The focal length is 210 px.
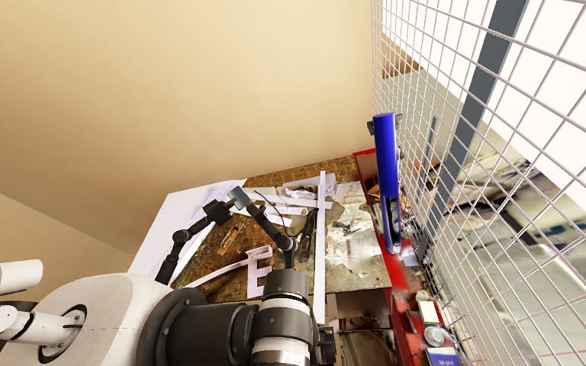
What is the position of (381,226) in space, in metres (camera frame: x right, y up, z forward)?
(0.433, -0.215, 1.027)

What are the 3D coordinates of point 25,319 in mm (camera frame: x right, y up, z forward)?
(-437, -223, 342)

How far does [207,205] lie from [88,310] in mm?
626

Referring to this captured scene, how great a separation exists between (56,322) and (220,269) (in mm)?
726

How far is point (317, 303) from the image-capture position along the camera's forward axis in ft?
2.874

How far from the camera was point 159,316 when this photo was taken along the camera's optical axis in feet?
1.271

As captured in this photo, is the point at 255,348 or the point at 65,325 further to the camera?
the point at 65,325

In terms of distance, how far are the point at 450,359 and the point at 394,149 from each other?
2.319ft

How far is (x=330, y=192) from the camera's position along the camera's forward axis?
1.232m

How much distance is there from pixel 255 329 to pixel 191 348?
0.119m

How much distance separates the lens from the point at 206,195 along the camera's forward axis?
151.8cm

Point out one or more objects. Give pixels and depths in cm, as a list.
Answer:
- long white board (320, 300): 87.8 cm
- white strip (301, 203): 124.4 cm
- small box (430, 318): 75.1 cm
- blue cylinder (389, 203): 84.5 cm

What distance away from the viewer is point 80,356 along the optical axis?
35.0cm

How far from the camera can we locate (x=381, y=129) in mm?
730

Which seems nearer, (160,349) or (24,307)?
(160,349)

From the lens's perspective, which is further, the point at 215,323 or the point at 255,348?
the point at 215,323

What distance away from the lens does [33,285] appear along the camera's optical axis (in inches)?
12.70

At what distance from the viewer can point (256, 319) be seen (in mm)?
370
